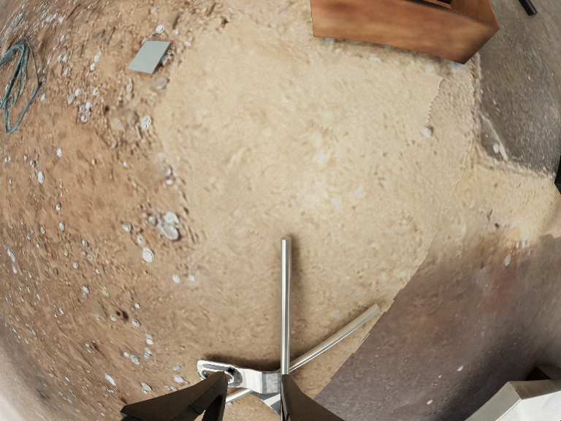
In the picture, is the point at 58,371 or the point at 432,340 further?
the point at 58,371

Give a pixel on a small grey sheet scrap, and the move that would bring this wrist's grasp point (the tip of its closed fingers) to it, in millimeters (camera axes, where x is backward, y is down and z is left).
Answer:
[155, 48], offset (-33, -243, 91)

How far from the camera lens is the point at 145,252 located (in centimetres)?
18.6

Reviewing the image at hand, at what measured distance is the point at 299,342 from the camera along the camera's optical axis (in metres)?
0.186

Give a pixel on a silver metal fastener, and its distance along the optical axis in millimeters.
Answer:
(247, 379), 178 millimeters

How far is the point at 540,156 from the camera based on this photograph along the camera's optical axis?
136mm

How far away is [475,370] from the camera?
18.4cm

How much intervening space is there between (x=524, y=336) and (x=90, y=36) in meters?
0.633

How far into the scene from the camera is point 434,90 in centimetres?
13.8

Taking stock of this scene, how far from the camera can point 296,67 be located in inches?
5.84

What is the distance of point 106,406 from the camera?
0.210 meters

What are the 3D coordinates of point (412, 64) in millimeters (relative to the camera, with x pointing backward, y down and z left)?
(-138, -106, -96)

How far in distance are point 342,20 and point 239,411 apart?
13.57 inches

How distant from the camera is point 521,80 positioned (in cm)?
12.8

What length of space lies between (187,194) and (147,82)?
0.344 ft

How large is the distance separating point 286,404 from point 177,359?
0.169 m

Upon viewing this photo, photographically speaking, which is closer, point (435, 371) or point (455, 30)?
point (455, 30)

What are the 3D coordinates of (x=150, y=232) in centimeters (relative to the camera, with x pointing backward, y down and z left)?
(-18.4, 1.9, 10.8)
